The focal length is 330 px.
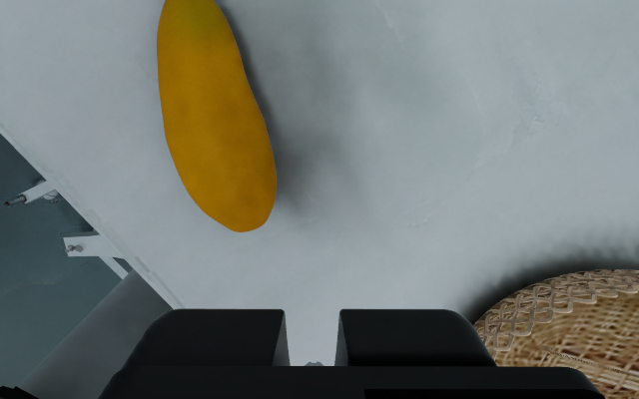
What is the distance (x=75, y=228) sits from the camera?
1.033 meters

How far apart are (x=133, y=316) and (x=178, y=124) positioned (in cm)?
42.9

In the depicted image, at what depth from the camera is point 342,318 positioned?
4.9cm

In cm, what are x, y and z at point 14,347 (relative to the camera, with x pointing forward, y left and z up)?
(115.5, 107.8, -52.4)

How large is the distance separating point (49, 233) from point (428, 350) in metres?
1.321

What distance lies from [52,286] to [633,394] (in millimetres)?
1426

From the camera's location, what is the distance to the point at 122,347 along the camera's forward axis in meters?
0.434

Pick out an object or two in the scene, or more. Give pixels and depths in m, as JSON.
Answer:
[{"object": "yellow elongated fruit", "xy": [211, 154], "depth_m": 0.173}]

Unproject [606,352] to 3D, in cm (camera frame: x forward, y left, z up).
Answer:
(29.6, -26.0, -13.9)

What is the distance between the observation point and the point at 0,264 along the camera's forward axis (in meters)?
1.058

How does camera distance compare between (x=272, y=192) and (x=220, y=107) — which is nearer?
(x=220, y=107)

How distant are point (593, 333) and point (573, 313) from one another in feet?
0.105

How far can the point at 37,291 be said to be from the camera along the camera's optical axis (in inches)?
43.04

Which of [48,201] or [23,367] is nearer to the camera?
[48,201]

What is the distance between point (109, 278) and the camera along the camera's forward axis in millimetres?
1092

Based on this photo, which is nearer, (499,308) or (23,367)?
(499,308)

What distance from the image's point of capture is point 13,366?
1.179 m

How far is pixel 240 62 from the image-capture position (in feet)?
0.616
